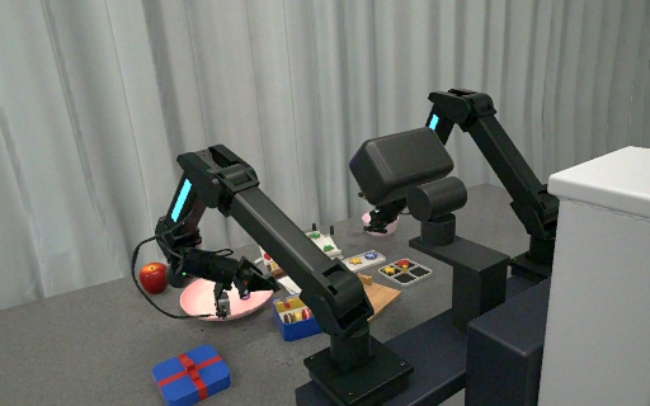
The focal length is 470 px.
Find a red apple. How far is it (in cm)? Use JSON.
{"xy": [156, 272], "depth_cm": 124.7}
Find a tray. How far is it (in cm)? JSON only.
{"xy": [400, 278], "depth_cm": 126.8}
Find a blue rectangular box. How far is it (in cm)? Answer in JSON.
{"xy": [183, 382], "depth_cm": 90.3}
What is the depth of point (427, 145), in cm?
88.6
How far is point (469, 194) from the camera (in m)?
1.85
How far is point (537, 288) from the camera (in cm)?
77.4
